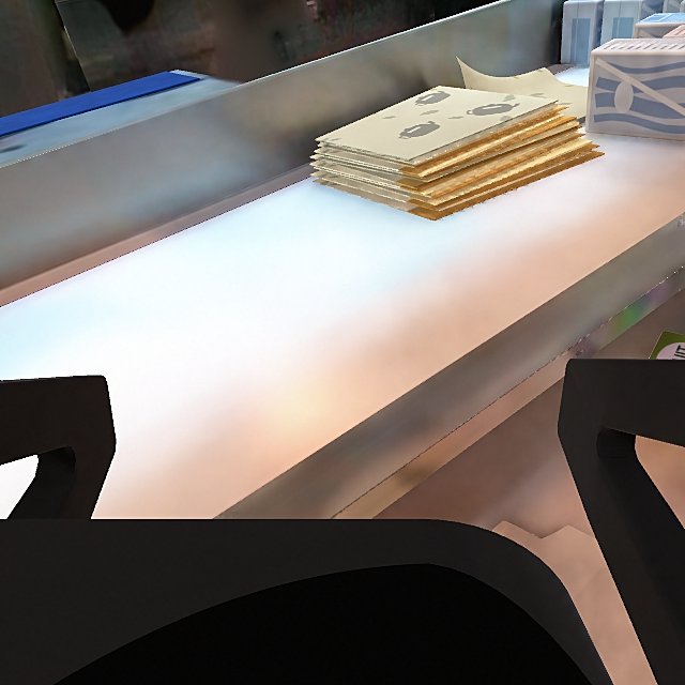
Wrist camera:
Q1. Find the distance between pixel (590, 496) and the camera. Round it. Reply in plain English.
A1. Depth: 3 inches.

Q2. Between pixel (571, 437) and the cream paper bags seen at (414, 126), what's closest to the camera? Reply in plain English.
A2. That's pixel (571, 437).

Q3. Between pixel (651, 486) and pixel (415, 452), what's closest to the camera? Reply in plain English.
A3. That's pixel (651, 486).

